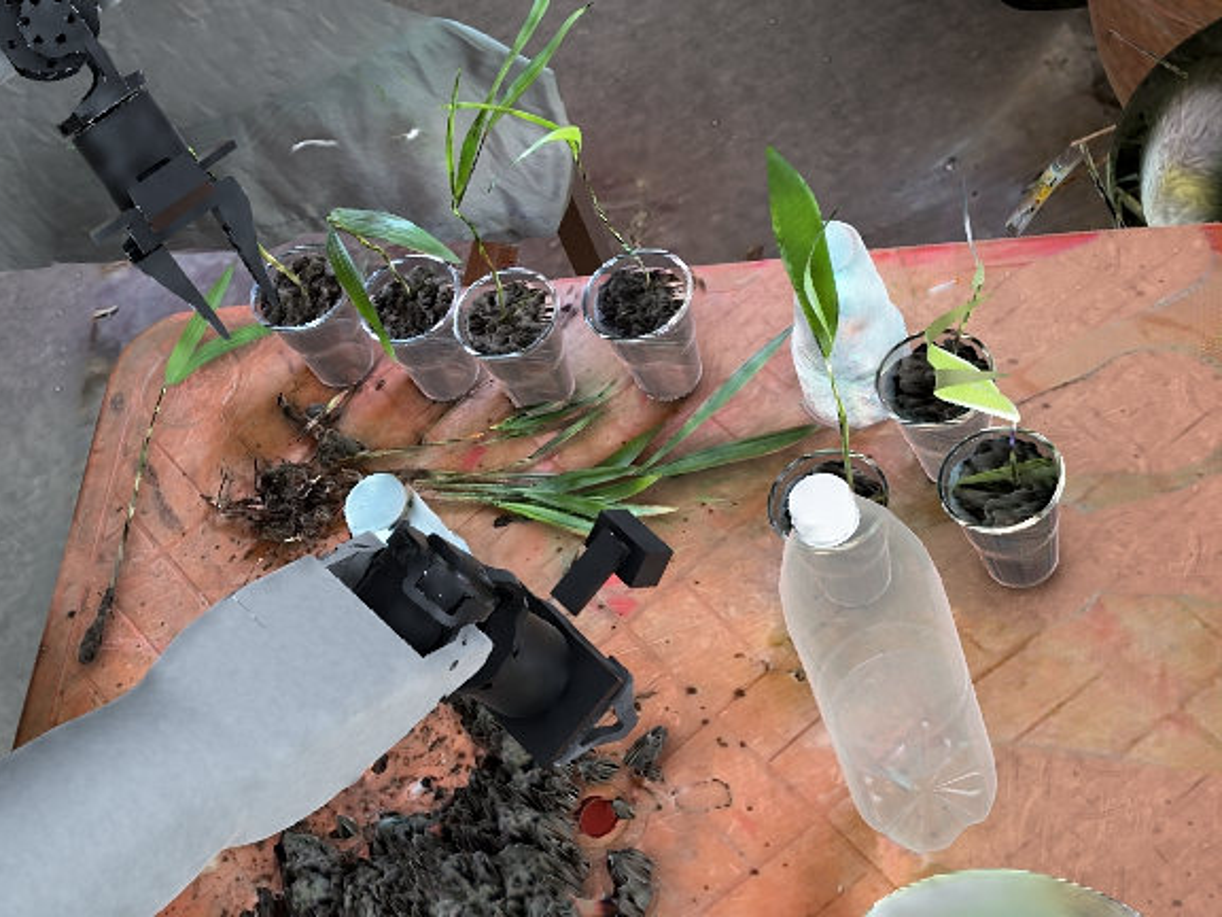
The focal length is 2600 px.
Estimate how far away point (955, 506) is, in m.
1.509
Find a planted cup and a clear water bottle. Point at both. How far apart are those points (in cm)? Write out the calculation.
Planted cup: pixel (1006, 518), depth ≈ 149.3 cm
Clear water bottle: pixel (843, 618), depth ≈ 129.0 cm
Difference across the image ≈ 13.6 cm
Depth difference = 149.3 − 129.0 = 20.3 cm
Straight-line distance = √(difference across the image² + depth difference²) = √(13.6² + 20.3²) = 24.4 cm
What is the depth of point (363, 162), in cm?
196.9
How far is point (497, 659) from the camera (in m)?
1.392
